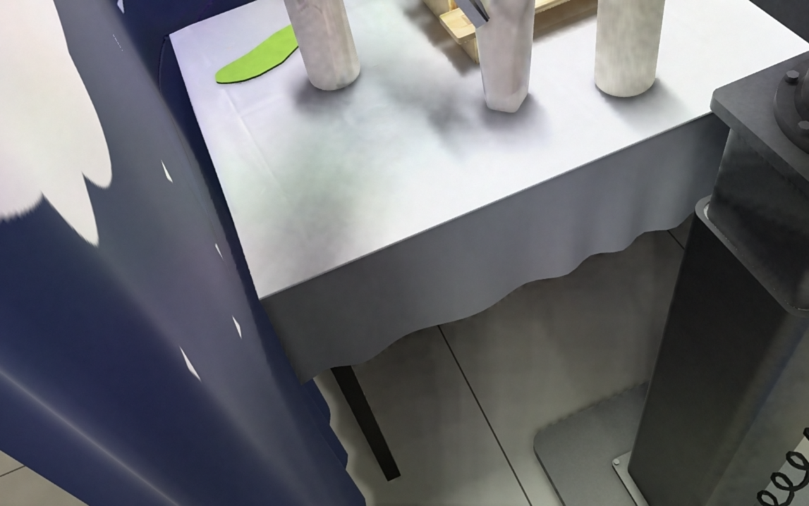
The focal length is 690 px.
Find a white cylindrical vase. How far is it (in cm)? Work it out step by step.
Pixel: (311, 24)
Edges: (299, 47), (351, 33)
Size in the image = sqrt((351 - 299)**2 + (47 - 33)**2) = 54 px
True size ~ 7.6 cm
Distance = focal length * true size / size in the image = 690 * 7.6 / 54 = 97.1 cm
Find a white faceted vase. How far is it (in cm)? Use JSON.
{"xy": [507, 22], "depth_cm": 79.7}
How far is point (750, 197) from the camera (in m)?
0.624
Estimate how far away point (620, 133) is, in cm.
87.0
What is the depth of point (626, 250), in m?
1.653
